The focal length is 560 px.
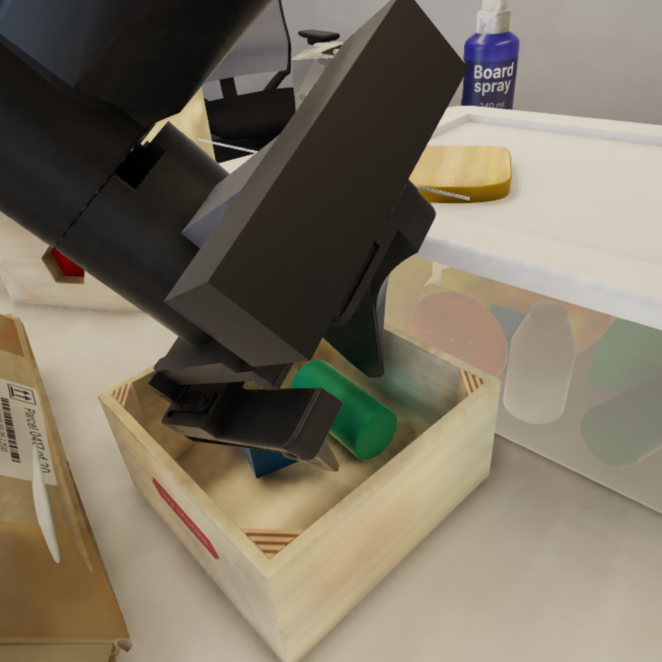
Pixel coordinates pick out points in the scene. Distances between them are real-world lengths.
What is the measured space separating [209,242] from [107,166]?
0.061 m

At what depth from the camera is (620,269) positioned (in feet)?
0.666

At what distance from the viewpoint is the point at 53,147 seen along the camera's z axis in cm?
15.5

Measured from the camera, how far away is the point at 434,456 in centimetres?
23.0

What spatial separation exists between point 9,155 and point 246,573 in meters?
0.151

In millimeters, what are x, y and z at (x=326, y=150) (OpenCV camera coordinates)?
(-1, -37, 116)

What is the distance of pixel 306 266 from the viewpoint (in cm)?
11.1

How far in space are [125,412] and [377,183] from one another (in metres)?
0.174

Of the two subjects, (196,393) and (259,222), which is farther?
(196,393)

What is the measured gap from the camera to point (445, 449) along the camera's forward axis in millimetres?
235

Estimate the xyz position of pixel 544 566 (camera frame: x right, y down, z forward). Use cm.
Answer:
(9.1, 10.1, 24.1)

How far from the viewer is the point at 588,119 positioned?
36.1 centimetres

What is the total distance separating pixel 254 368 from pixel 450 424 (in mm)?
101

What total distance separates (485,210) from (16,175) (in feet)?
0.644

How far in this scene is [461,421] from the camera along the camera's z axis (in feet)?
0.772

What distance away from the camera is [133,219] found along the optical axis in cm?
16.6

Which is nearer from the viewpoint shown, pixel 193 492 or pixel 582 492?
pixel 193 492

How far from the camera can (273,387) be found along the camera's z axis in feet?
0.548

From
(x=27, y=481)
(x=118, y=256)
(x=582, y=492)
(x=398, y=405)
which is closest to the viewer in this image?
(x=118, y=256)

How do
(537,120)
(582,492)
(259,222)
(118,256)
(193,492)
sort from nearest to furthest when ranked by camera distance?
(259,222)
(118,256)
(193,492)
(582,492)
(537,120)

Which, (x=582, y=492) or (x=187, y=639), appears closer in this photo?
(x=187, y=639)

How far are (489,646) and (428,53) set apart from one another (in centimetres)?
20.7

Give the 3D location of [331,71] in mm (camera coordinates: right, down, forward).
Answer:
(0, -64, 139)
